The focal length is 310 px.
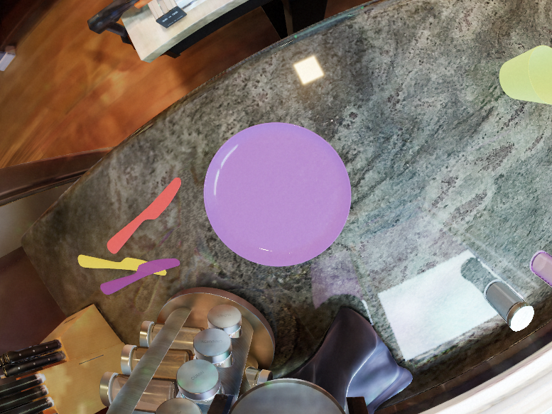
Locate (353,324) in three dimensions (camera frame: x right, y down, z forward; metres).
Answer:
(0.107, 0.165, 0.406)

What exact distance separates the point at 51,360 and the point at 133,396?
20.9cm

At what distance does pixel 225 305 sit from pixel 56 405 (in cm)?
30.1

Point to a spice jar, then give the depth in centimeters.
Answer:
(214,350), 31.3 centimeters

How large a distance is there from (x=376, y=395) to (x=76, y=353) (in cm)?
50.2

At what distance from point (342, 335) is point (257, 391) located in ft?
1.103

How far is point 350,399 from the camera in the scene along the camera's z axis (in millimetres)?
95

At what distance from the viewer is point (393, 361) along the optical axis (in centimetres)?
43.5

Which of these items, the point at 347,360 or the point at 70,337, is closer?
the point at 347,360

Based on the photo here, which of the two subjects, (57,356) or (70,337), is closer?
(57,356)

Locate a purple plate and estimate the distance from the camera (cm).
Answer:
(256,187), 40.4 cm

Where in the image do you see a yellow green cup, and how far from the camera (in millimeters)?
(533,70), 300 millimeters

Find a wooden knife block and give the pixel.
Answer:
(84,365)

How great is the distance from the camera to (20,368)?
11.26 inches

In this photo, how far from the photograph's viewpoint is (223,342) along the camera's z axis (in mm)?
324

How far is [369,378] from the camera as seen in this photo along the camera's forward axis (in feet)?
1.387

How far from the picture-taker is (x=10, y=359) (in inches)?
10.83

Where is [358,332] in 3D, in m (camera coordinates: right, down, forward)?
(0.110, 0.171, 0.390)

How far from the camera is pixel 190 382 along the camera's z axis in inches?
10.27
